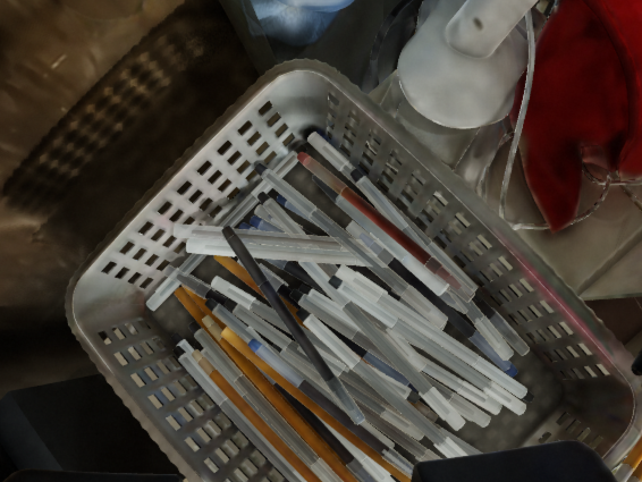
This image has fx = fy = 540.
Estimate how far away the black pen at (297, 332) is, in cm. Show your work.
Actual span ≈ 14.1 cm
Edge pixels: (225, 226), (359, 423)
Span in the image = √((359 − 225)² + (423 − 226)²) = 238 px
Distance = focal length × actual span ÷ span in the image = 540 × 14.1 ÷ 238 = 32.0 cm
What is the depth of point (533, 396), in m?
0.315
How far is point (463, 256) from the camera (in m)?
0.314
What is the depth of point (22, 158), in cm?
34.2
